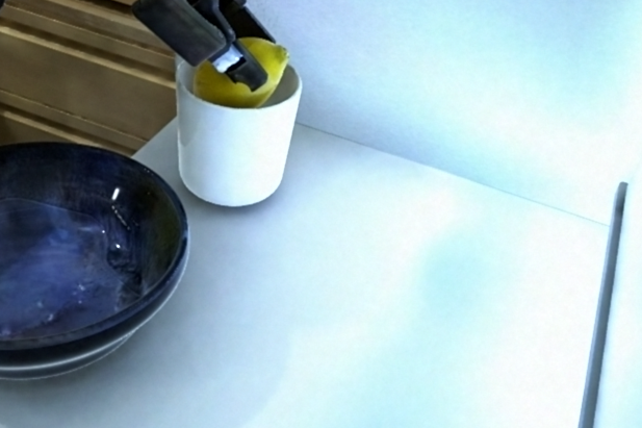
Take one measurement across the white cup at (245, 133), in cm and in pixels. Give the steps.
Actual size ≈ 8.3 cm
Edge pixels: (177, 127), (290, 137)
Apparent size = √((290 - 177)² + (137 - 127)²) = 113 px
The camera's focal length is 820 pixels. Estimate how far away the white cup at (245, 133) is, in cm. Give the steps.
Depth = focal length · actual size / apparent size = 820 · 8.3 / 113 = 60.2 cm
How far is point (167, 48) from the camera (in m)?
1.018
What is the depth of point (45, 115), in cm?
116.3
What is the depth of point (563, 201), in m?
0.685
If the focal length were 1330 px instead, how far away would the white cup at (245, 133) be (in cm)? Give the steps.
Depth = focal length · actual size / apparent size = 1330 · 8.3 / 113 = 97.7 cm
